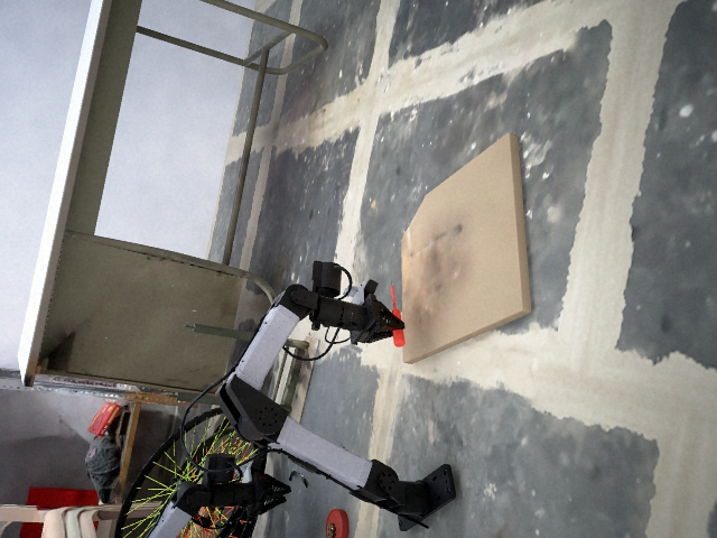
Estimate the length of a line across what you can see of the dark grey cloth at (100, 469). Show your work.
Actual span ~ 12.7 cm
Edge pixels: (86, 469), (119, 469)
Span in pixels = 119 - 86 = 33 px
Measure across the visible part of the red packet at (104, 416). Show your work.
Actual span ~ 14.7 cm
Edge pixels: (94, 433), (113, 404)
Span in pixels = sqrt((113 - 94)**2 + (433 - 404)**2) = 35 px
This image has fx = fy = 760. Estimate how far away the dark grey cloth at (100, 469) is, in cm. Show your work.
Distance = focal length * actual span / span in pixels = 760 * 12.7 / 33 = 292.5 cm
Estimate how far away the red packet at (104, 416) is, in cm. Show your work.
Distance = focal length * actual span / span in pixels = 760 * 14.7 / 35 = 319.2 cm
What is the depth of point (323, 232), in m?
2.282
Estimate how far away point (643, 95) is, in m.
1.200
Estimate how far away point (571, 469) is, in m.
1.185
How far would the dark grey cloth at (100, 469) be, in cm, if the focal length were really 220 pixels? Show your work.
Distance = focal length * actual span / span in pixels = 220 * 12.7 / 33 = 84.7 cm
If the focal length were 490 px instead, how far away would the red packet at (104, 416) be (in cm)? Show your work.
Distance = focal length * actual span / span in pixels = 490 * 14.7 / 35 = 205.8 cm
